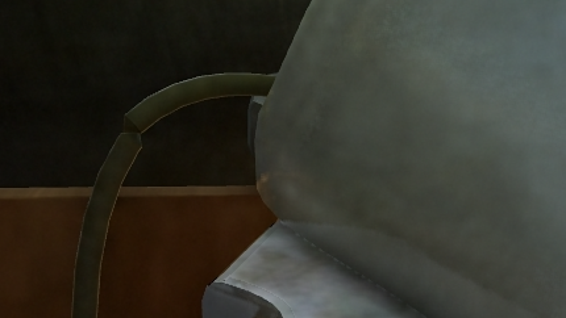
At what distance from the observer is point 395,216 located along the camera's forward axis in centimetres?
8.3

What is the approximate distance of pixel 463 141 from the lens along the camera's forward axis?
0.250ft

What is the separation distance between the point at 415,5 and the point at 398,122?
0.67 inches

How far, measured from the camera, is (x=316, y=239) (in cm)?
10.0

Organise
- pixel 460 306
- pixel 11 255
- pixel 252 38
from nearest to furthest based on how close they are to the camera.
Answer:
pixel 460 306
pixel 11 255
pixel 252 38

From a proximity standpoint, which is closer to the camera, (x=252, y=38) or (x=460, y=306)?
(x=460, y=306)

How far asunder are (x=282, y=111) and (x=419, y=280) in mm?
43

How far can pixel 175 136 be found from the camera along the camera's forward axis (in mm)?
277

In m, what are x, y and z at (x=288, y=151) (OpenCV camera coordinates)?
(0.001, -0.001, 0.105)

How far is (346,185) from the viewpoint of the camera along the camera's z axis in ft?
0.30

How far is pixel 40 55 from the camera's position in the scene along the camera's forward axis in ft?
0.86

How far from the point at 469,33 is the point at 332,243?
3.7cm

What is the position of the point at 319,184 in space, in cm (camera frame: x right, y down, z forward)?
(0.6, 0.4, 9.7)

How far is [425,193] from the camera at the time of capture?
79mm

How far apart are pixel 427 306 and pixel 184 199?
13.2 cm

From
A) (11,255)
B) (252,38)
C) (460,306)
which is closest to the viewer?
(460,306)

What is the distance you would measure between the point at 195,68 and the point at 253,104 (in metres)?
0.07

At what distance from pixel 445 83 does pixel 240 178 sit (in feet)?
0.70

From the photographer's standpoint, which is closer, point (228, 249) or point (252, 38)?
point (228, 249)

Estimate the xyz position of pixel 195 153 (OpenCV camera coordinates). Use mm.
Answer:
(-37, -3, 281)

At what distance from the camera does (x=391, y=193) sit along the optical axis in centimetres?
8.4

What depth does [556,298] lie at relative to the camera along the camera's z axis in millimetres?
61
